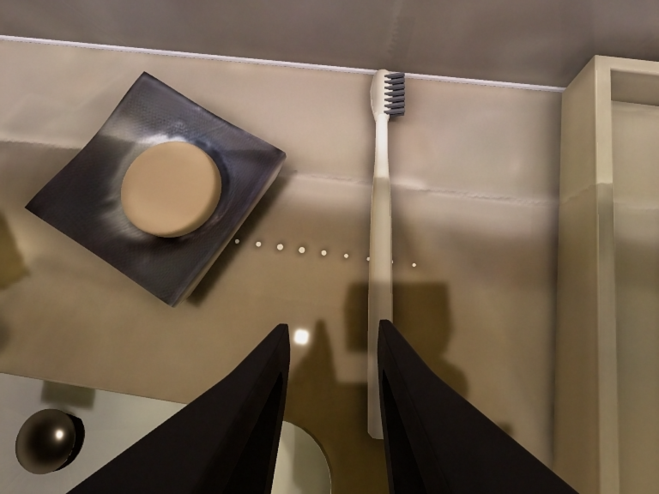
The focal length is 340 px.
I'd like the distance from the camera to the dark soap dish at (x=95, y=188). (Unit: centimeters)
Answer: 17.0 cm or so.
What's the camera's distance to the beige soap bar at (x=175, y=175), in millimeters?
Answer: Estimated at 163 mm.
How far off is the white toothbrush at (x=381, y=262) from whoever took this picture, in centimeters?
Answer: I'd estimate 16.4 cm.
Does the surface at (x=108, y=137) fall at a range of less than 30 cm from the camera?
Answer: Yes
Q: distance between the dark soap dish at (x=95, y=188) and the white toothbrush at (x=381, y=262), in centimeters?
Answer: That's roughly 14.6 cm.
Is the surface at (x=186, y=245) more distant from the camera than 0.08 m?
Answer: Yes
